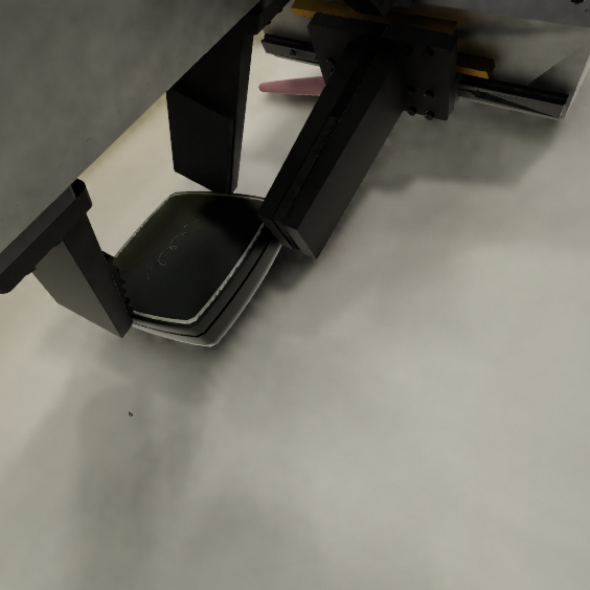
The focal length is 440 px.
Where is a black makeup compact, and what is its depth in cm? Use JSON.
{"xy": [191, 282], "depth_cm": 16.3}
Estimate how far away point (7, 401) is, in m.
0.186
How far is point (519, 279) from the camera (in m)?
0.149
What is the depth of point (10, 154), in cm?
6.6
